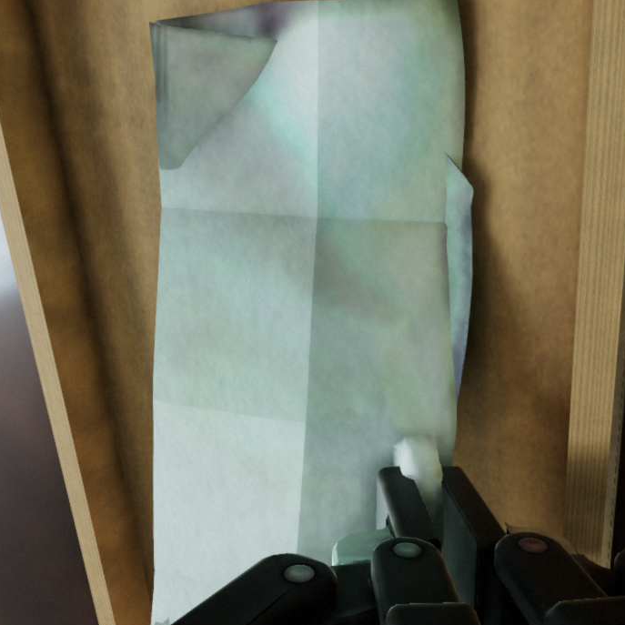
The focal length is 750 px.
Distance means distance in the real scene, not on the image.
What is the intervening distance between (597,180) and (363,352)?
0.199 feet

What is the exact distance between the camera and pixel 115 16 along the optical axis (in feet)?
0.611

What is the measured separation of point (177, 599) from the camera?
18.6cm

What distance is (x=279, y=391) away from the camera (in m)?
0.166

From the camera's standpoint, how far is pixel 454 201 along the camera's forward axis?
0.160 metres

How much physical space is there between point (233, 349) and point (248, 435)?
0.020 m

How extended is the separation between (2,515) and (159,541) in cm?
15.7

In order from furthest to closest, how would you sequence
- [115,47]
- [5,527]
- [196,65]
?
[5,527]
[115,47]
[196,65]

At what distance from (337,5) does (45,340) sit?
5.01 inches

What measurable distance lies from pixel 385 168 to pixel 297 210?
0.021 metres

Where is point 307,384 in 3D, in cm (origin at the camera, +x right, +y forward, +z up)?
(-0.1, 16.4, -1.6)

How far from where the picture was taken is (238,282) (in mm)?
169

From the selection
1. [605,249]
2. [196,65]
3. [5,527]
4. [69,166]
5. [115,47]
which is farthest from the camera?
[5,527]

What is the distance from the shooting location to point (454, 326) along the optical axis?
16.5 cm

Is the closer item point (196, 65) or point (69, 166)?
point (196, 65)

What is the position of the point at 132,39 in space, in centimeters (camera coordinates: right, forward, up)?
(-4.4, 18.6, 6.7)

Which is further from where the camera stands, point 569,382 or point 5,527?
point 5,527

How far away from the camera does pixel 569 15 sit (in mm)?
139

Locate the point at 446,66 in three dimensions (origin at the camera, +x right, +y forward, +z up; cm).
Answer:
(2.7, 14.9, 4.9)

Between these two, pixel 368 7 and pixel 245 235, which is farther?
pixel 245 235

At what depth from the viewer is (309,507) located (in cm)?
16.9

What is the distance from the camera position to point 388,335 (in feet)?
0.540

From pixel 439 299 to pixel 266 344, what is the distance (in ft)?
0.130
